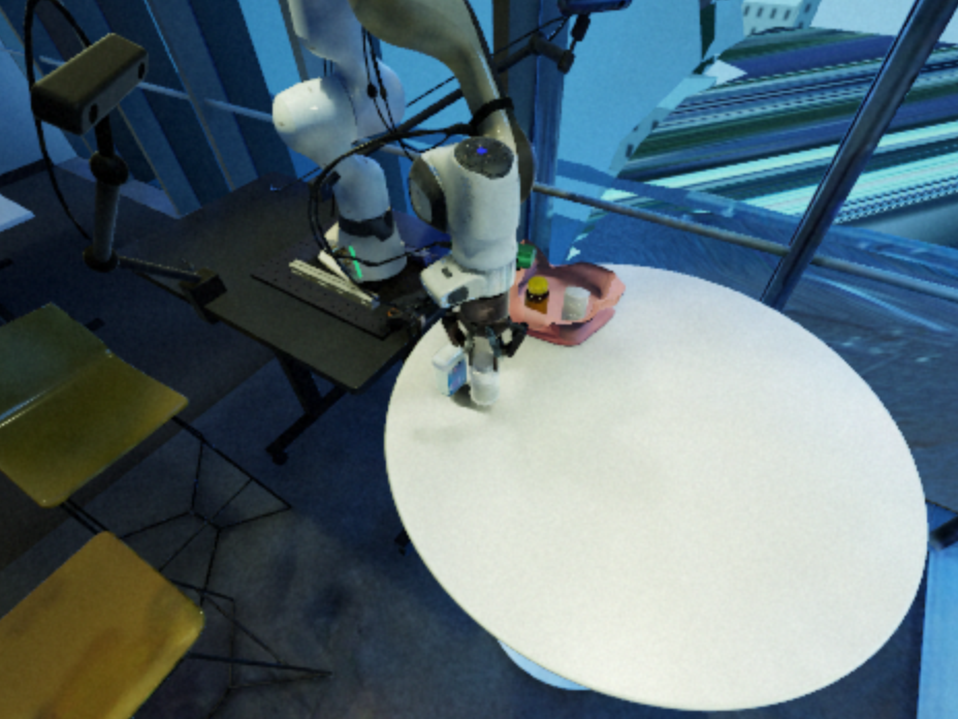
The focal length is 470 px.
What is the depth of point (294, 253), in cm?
124.0
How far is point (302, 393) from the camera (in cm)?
198.0
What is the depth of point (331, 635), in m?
1.62
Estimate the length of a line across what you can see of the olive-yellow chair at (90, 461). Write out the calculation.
Real size ≈ 43.5 cm
Edges: (52, 507), (159, 382)
Apparent size = √((159 - 52)² + (507 - 382)²) = 165 px
